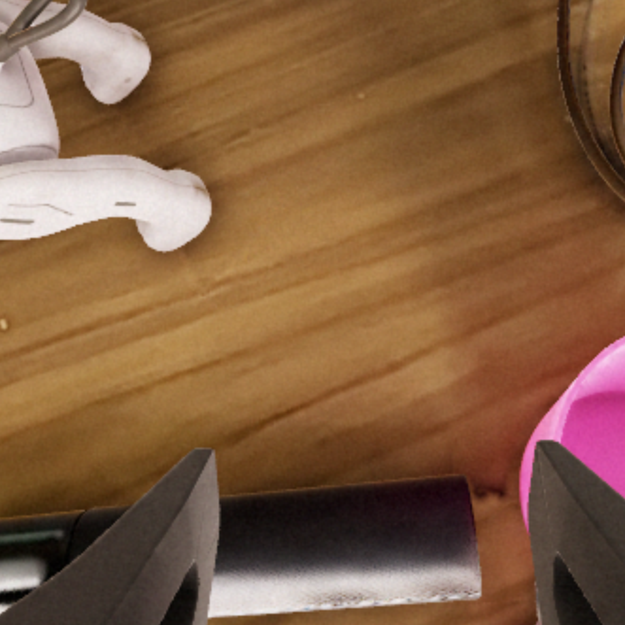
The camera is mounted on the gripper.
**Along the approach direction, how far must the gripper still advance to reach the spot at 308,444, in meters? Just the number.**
0.152

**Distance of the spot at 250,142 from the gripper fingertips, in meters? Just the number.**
0.257

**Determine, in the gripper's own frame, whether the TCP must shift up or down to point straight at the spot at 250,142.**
down

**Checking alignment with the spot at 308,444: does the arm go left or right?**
left

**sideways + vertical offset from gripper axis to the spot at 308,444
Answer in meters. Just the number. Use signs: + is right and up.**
-0.022, -0.127

